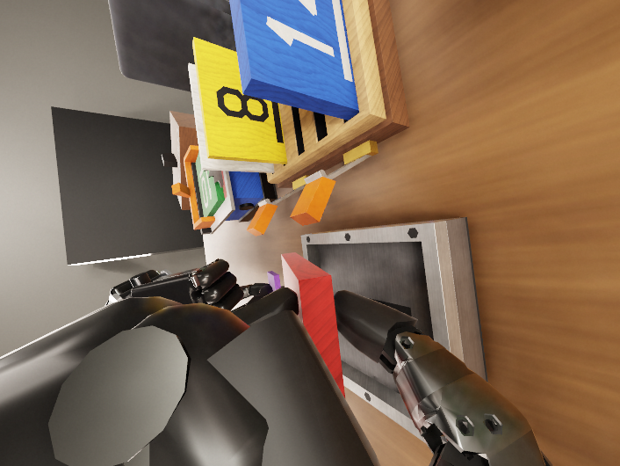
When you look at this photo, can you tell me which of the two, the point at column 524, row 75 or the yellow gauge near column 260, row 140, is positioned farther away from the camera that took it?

yellow gauge near column 260, row 140

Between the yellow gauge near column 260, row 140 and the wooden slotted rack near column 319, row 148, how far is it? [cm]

7.2

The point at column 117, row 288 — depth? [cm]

27.3

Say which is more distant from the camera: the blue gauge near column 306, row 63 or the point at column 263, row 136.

point at column 263, row 136

